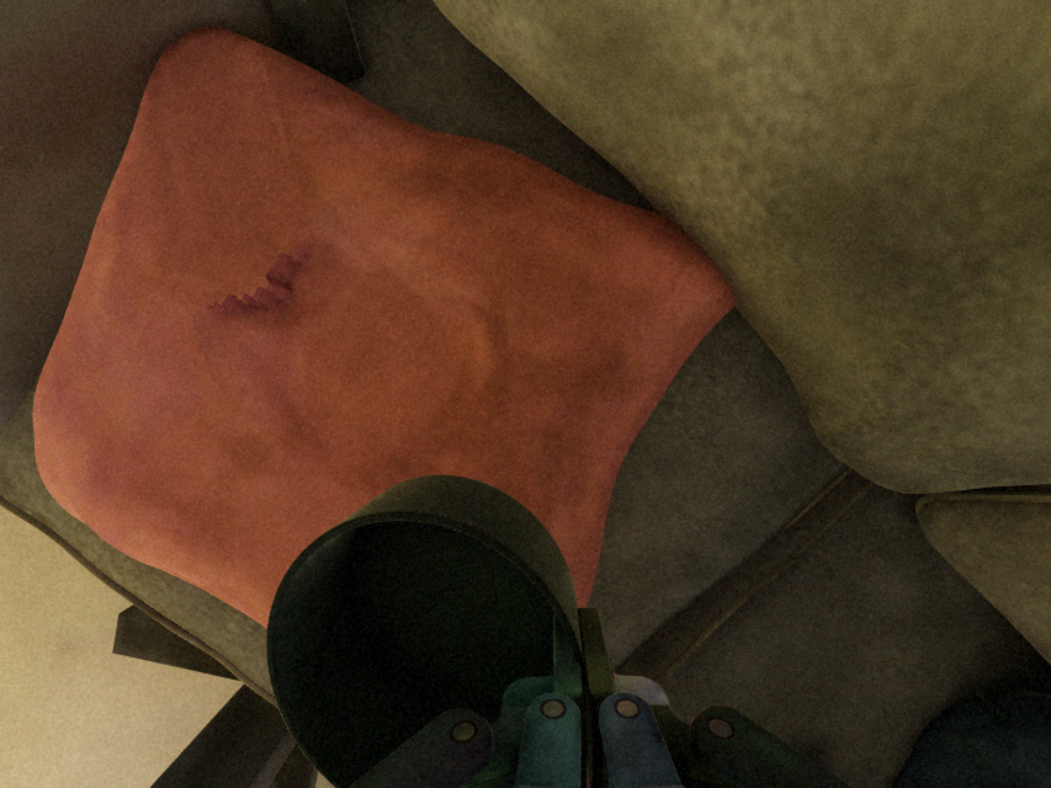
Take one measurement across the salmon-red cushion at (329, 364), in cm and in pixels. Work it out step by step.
Actual size ≈ 34.6 cm
Edges: (83, 260), (613, 484)
Size in the image = √((613 - 83)² + (484 - 260)²) = 575 px
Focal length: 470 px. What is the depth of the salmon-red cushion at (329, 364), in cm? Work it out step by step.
Depth = focal length × actual size / size in the image = 470 × 34.6 / 575 = 28.3 cm
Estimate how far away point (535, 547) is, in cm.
13.4
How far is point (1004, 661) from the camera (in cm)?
40.7
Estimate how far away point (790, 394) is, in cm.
41.4
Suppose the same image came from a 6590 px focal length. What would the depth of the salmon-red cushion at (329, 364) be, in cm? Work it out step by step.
Depth = focal length × actual size / size in the image = 6590 × 34.6 / 575 = 396.5 cm
